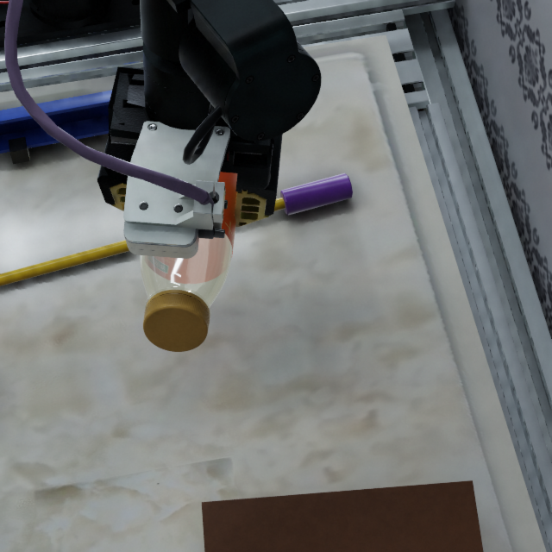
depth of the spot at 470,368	93 cm
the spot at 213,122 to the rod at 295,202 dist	29 cm
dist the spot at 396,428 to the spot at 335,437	4 cm
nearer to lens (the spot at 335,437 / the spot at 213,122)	The spot at 213,122
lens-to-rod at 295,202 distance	96 cm
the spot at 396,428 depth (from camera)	91 cm
